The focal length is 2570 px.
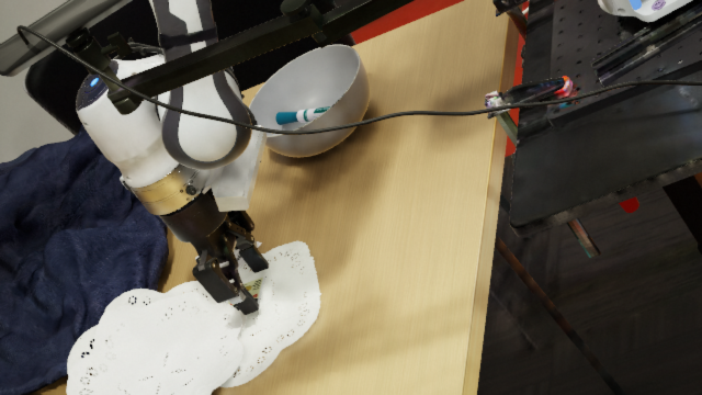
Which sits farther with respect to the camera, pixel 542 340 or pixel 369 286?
pixel 542 340

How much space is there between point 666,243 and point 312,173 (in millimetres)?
949

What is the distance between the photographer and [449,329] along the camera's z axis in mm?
2866

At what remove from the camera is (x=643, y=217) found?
4.123m

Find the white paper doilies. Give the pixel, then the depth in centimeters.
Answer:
(287, 319), 305.0 centimeters

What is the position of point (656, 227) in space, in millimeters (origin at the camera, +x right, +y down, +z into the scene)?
(485, 48, 4086)

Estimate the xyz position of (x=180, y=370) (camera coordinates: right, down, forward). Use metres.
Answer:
(-0.205, 0.208, 3.093)

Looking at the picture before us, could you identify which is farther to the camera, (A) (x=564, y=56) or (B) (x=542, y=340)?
(B) (x=542, y=340)

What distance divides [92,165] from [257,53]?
37.51 inches

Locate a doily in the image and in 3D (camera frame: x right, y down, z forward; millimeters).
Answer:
(135, 343), at (-265, 180, 3163)

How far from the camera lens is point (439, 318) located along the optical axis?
289.2 centimetres

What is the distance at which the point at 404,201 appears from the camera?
311.0 centimetres

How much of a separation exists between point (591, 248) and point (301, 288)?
35.3 centimetres

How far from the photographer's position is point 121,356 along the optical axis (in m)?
3.159

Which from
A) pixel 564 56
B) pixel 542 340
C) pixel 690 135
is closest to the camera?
pixel 690 135

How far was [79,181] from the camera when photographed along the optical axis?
3.457m

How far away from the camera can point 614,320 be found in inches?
156.26

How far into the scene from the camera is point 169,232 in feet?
11.009

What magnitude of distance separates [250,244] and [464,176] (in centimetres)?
27.3
